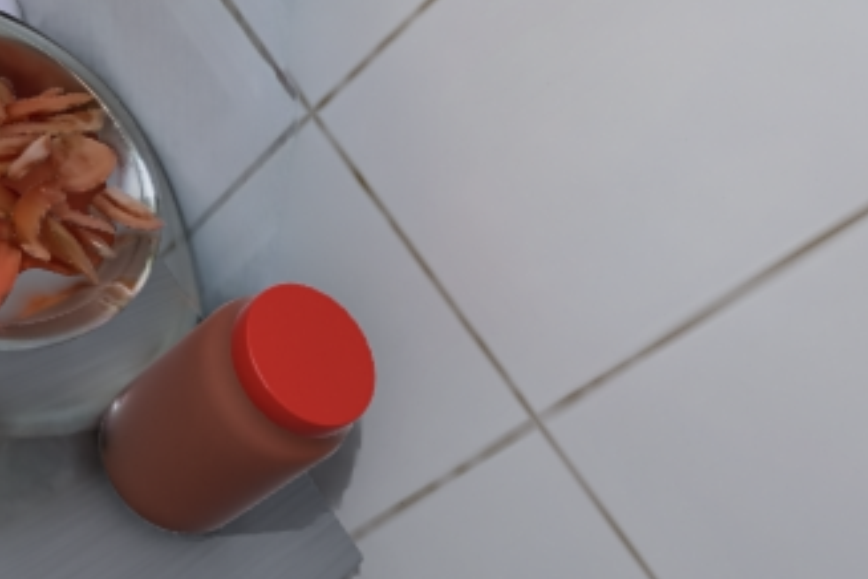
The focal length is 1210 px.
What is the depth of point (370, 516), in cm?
87.8
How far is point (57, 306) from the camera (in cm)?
77.4
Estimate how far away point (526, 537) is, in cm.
82.1
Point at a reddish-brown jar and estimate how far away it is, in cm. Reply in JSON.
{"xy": [184, 444], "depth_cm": 71.9}
